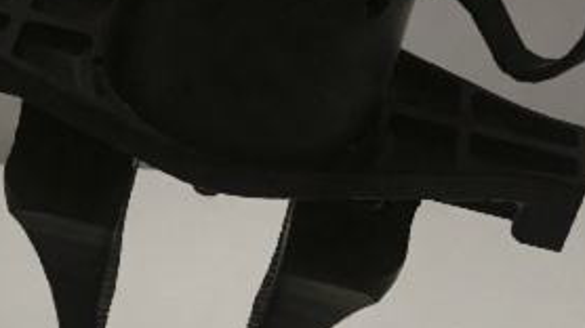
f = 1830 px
estimated depth of the surface at (503, 59) (centimeters)	34
line length the surface at (64, 114) to the surface at (503, 59) (centimeters)	9
the surface at (301, 24) observed depth (centimeters)	33
camera-nearest of the surface at (548, 41) and the surface at (278, 169)	surface at (278, 169)
